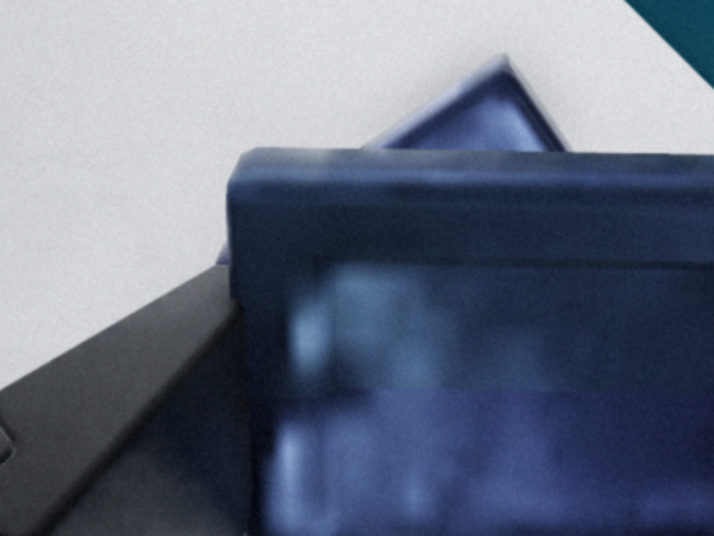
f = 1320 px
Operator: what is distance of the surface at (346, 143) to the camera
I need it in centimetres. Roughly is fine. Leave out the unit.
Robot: 18
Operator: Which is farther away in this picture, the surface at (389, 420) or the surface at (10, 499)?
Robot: surface at (389, 420)
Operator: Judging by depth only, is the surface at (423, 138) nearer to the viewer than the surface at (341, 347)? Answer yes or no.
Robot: No
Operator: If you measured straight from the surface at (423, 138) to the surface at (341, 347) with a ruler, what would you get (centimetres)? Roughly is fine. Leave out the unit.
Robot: 7
